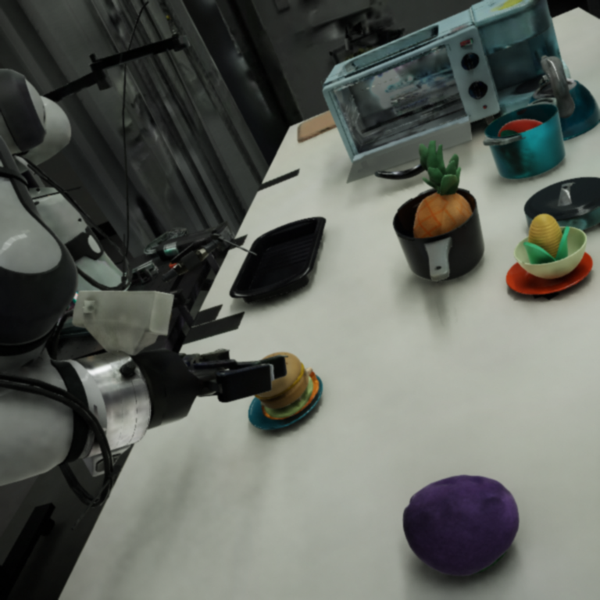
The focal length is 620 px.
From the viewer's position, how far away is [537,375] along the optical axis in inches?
24.60

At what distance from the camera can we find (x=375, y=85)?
1395 millimetres

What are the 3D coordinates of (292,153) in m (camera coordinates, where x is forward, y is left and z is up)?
(1.746, 0.021, 0.414)

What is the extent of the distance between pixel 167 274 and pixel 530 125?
640 millimetres

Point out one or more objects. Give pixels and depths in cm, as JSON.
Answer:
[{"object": "black baking pan", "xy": [289, 262], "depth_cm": 111.4}, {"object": "purple toy", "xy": [468, 519], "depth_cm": 45.6}, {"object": "black saucepan", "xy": [454, 250], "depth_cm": 80.4}, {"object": "teal pot", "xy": [508, 155], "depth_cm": 98.1}, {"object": "pineapple plushie", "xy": [441, 216], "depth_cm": 80.6}, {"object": "light brown cutting board", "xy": [319, 122], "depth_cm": 187.1}]

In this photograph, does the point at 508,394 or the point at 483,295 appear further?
the point at 483,295

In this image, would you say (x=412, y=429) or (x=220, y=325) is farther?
(x=220, y=325)

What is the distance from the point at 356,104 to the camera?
4.684 ft

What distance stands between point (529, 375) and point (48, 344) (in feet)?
2.439

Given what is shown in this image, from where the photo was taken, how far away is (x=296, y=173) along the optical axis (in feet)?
5.153

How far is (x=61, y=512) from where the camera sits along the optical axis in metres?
2.135

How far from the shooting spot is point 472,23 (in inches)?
45.65

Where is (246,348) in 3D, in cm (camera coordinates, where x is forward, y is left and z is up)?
(92.6, 8.0, -7.2)

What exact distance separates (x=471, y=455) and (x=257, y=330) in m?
0.455

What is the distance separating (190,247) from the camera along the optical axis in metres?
1.279

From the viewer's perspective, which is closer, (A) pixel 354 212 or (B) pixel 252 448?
(B) pixel 252 448

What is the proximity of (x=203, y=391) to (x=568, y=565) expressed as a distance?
1.137ft

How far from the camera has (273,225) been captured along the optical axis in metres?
1.322
